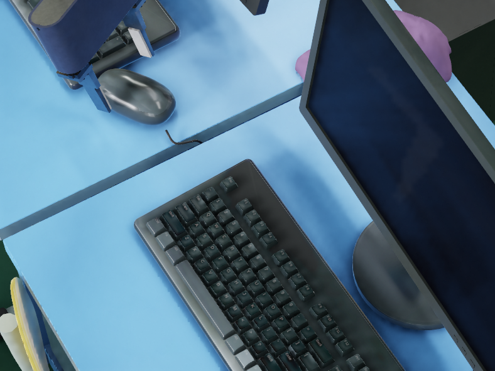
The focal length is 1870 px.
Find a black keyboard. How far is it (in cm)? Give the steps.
Location: (266, 304)
Edge pixels: (208, 340), (322, 257)
Span in the image = √((322 - 208)² + (340 - 257)²) = 141 px
Actual span ≈ 16.8 cm
Depth = focal length × actual span / span in the image = 1870 × 16.8 / 141 = 222.8 cm
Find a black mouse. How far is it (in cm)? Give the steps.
Location: (130, 88)
Edge pixels: (125, 117), (144, 75)
Span in the image = √((144 - 125)² + (117 - 75)²) = 46 px
Actual span ≈ 5.8 cm
Depth = focal length × actual span / span in the image = 1870 × 5.8 / 46 = 235.8 cm
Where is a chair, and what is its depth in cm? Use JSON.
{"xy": [23, 350], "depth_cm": 228.5}
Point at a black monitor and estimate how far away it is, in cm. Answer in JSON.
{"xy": [441, 243], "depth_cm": 205.4}
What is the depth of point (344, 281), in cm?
222.0
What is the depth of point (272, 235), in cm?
222.3
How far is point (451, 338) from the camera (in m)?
2.17
